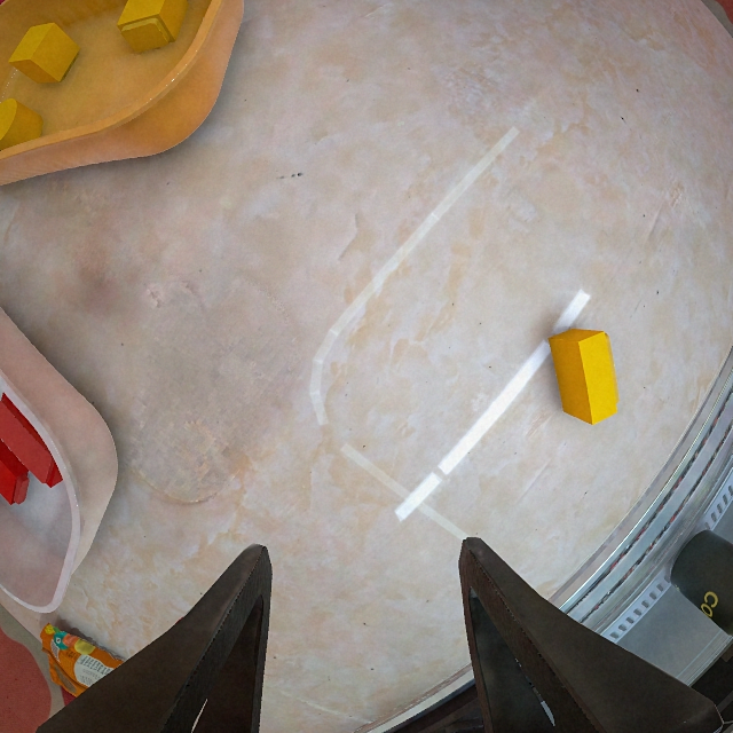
From the camera, how far is the spot at pixel column 377, row 255 in centimeters?
=> 19.1 centimetres
Tell me the distance from the camera to the yellow toy brick near column 594, row 376. Answer in centimeters.
=> 17.4 centimetres
From where the camera is, is the spot at pixel column 34, row 278 the more distant one compared to the spot at pixel column 719, row 410?
=> nope
Now find how far the yellow toy brick near column 594, row 376 is from the spot at pixel column 282, row 341. Answer in centimeters.
=> 16.8 centimetres
